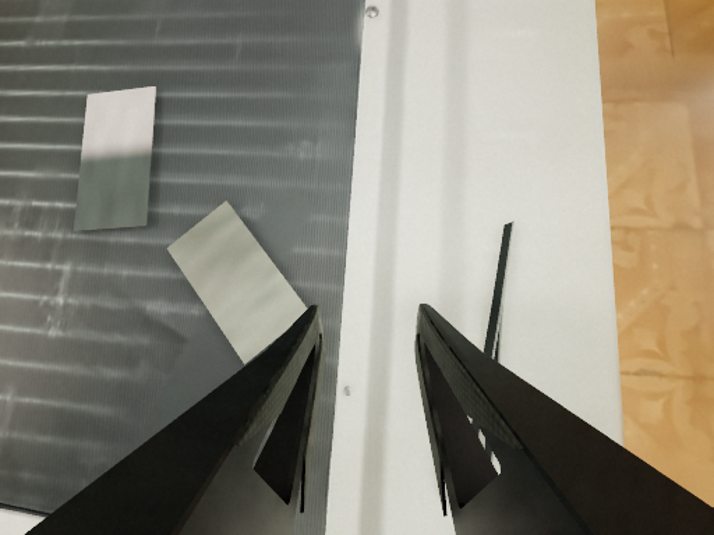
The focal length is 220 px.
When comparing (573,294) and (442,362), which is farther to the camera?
(573,294)

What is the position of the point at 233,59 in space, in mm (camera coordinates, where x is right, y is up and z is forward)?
(-90, 152, 162)

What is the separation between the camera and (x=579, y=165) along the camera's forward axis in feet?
0.433

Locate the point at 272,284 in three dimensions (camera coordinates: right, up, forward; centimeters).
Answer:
(-5.2, -1.1, 13.7)

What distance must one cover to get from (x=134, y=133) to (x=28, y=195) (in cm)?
9.4

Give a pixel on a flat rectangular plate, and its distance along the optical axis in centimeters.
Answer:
(102,170), 15.6 centimeters

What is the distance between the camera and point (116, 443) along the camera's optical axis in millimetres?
138

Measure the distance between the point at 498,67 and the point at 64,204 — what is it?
31.3cm

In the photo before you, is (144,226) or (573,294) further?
(144,226)

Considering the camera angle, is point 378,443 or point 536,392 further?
point 378,443

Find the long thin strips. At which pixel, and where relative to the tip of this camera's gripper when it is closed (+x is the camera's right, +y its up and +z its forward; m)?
[497,330], offset (0.072, -0.013, 0.024)

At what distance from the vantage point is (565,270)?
126 mm

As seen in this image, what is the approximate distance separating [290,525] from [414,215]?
0.461 feet

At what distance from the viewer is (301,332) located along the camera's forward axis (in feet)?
0.239

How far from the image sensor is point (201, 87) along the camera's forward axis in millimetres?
162

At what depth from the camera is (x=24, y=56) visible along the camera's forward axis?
17.8 cm

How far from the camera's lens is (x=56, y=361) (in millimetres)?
147

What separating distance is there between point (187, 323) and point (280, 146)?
0.132m

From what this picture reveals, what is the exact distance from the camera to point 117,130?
0.522 feet
